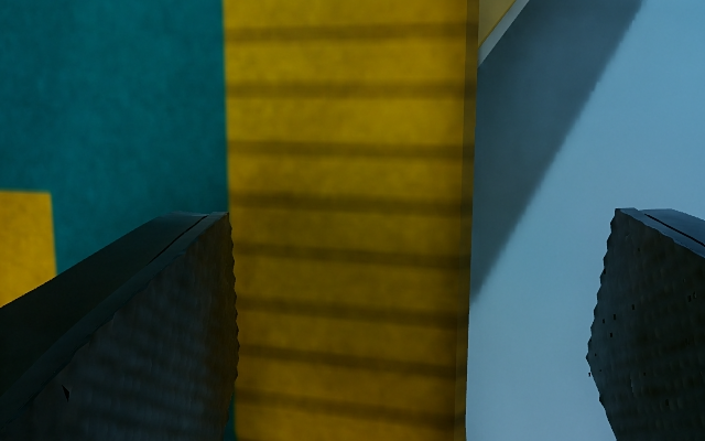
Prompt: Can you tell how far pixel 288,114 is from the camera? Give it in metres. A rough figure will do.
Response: 0.09 metres

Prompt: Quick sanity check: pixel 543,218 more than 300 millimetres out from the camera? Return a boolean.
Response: false

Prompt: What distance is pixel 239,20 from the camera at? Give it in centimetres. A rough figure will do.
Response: 9 centimetres

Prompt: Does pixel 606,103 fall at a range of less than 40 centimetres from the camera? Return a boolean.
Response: true

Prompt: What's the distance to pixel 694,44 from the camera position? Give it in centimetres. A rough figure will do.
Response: 20 centimetres

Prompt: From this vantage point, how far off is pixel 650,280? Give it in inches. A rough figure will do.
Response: 3 inches

